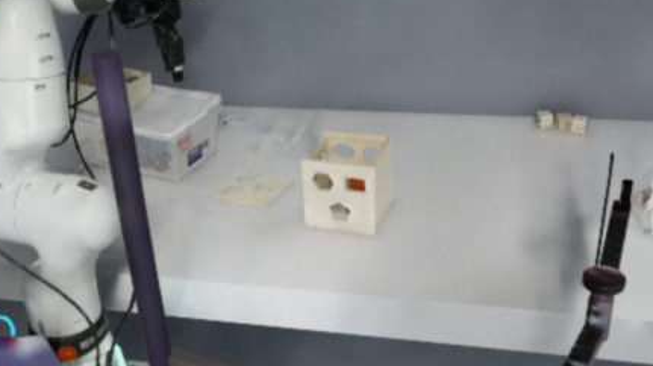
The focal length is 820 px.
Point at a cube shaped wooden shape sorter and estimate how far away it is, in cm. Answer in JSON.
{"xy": [320, 192], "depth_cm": 152.5}
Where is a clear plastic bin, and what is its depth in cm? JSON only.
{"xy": [171, 156], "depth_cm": 172.5}
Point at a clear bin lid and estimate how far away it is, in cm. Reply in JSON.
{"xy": [152, 118], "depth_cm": 178.3}
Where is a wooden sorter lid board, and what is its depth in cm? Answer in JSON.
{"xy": [250, 198], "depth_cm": 167.4}
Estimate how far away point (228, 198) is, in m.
1.681
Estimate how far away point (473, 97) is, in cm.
193.8
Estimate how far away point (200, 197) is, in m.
1.703
